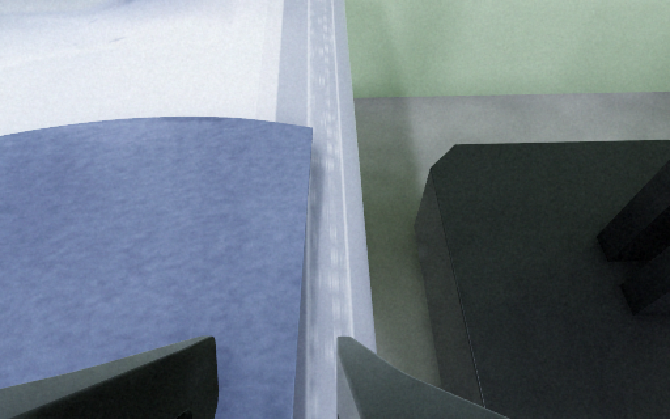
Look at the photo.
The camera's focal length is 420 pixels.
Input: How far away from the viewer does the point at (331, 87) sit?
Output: roughly 19.9 cm
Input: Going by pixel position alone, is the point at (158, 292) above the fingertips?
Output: yes
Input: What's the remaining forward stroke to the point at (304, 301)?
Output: roughly 4.7 cm
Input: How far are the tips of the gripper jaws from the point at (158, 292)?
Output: roughly 5.4 cm
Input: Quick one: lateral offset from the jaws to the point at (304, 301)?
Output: right by 0.2 cm
